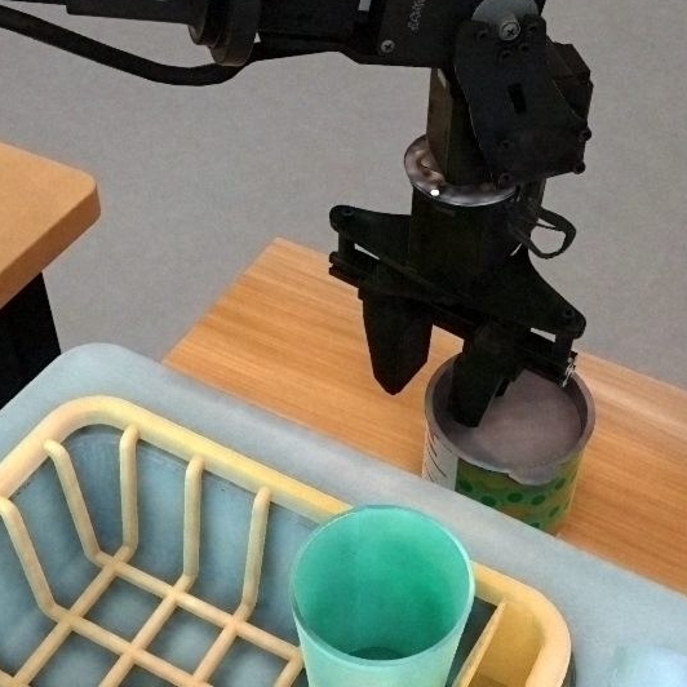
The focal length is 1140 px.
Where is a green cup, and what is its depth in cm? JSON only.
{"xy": [369, 624], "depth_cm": 35.5}
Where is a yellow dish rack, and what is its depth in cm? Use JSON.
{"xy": [216, 457], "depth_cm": 36.5}
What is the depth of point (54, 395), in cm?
39.0
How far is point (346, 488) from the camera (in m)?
0.37
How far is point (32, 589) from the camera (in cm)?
37.5
